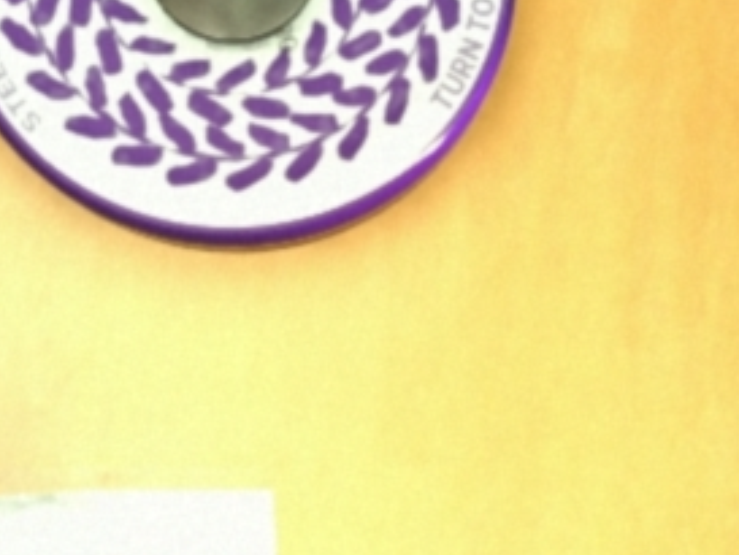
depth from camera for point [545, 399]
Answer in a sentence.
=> Seen from the camera, point [545, 399] lies at a depth of 0.141 m.
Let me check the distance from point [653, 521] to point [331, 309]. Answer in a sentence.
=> The vector from point [653, 521] to point [331, 309] has a length of 0.046 m.
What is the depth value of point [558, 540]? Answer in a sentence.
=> Looking through the camera, point [558, 540] is about 0.140 m away.
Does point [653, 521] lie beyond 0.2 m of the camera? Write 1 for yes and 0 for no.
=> 0
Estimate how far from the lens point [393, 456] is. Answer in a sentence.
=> Relative to the camera, point [393, 456] sits at a depth of 0.140 m.
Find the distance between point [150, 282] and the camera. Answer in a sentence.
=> The depth of point [150, 282] is 0.142 m.
